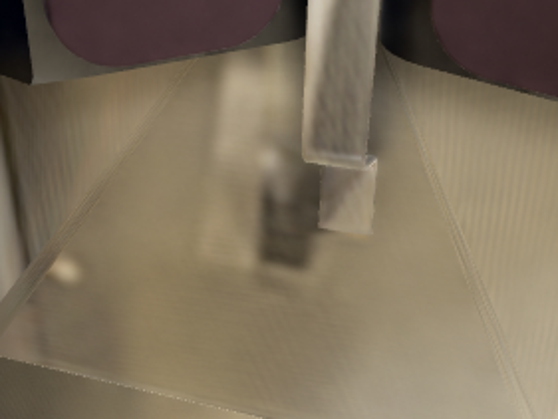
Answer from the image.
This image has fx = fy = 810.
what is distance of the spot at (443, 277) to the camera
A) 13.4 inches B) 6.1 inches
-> B) 6.1 inches
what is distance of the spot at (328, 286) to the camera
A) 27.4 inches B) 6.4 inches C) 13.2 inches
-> B) 6.4 inches
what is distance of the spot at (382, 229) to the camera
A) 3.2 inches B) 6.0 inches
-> B) 6.0 inches
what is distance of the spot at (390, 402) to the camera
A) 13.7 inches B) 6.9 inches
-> B) 6.9 inches
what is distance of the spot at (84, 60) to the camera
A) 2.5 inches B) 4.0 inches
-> B) 4.0 inches
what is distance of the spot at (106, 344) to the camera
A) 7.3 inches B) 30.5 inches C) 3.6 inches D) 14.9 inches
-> A) 7.3 inches
